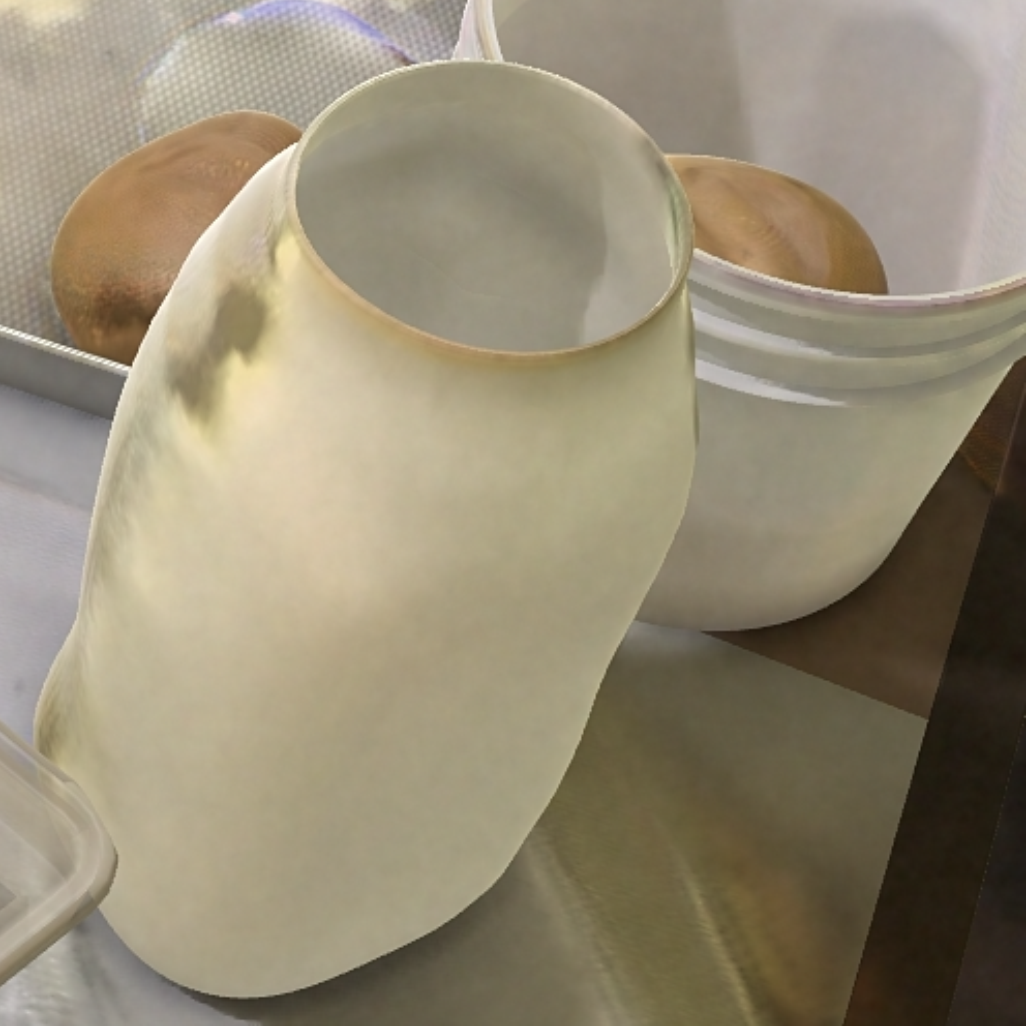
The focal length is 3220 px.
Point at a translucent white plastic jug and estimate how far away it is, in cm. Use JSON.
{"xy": [332, 377], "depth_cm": 76.3}
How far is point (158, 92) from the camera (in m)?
1.190
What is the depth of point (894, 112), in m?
1.111
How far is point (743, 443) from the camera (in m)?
0.982
